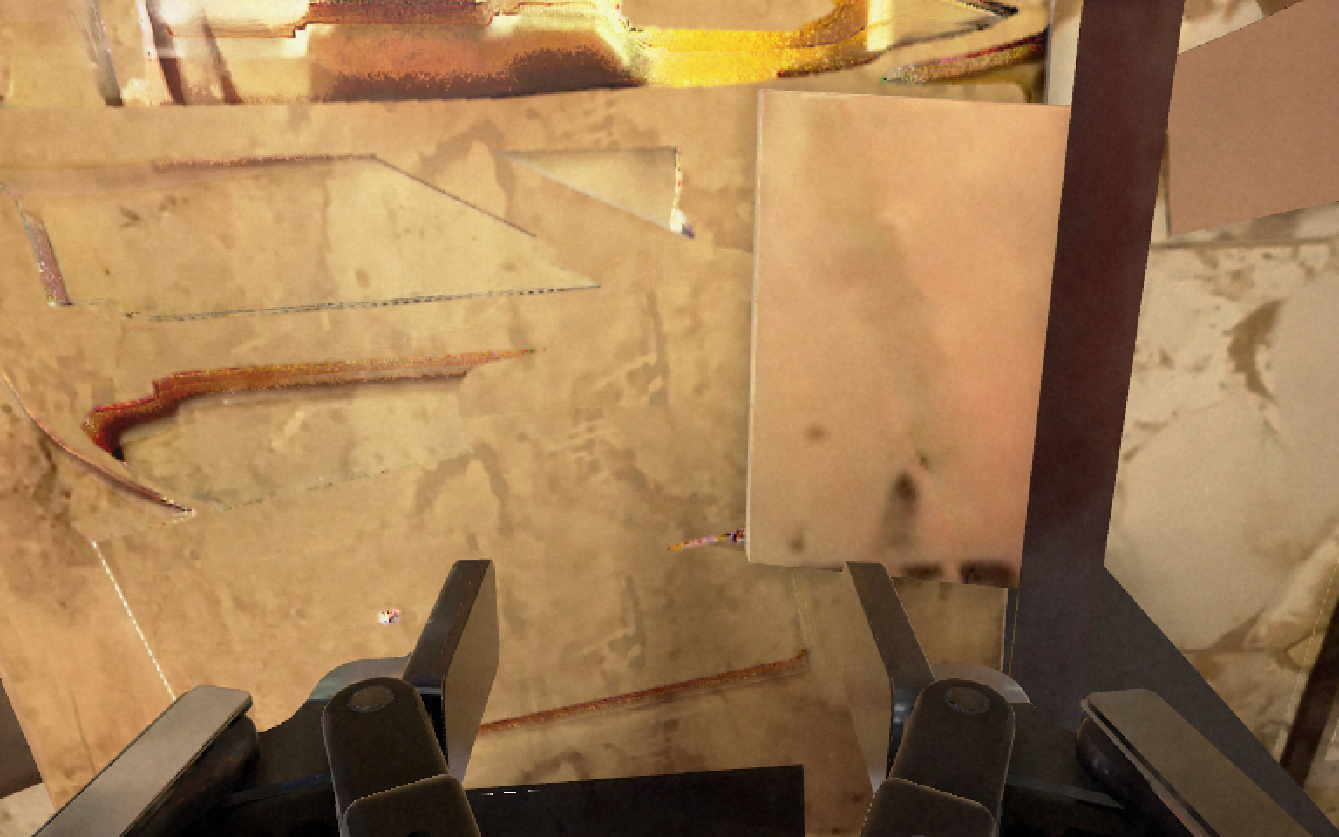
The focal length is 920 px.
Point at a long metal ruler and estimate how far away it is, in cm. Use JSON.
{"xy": [1128, 54], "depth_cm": 24.3}
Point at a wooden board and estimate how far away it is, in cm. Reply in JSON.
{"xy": [933, 489], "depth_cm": 28.8}
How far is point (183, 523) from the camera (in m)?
0.30
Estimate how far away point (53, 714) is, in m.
0.33
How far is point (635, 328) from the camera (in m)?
0.28
